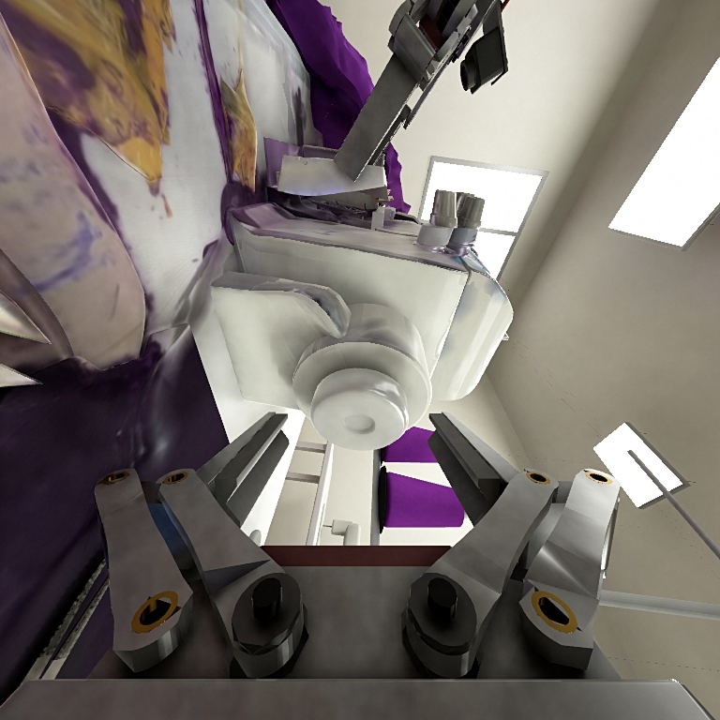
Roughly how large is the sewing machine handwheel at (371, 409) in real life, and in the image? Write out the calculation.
Actual size: about 6.1 cm
Opposite edges: (310, 409), (407, 409)
Size in the image = 407 - 310 = 97 px
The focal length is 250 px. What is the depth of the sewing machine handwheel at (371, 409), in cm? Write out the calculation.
Distance from the camera = focal length * actual size / size in the image = 250 * 6.1 / 97 = 15.7 cm
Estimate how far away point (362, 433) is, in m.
0.168
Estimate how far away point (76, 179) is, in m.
0.078
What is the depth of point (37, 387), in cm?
7.6
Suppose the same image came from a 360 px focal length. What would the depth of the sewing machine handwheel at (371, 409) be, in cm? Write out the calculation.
Distance from the camera = focal length * actual size / size in the image = 360 * 6.1 / 97 = 22.6 cm
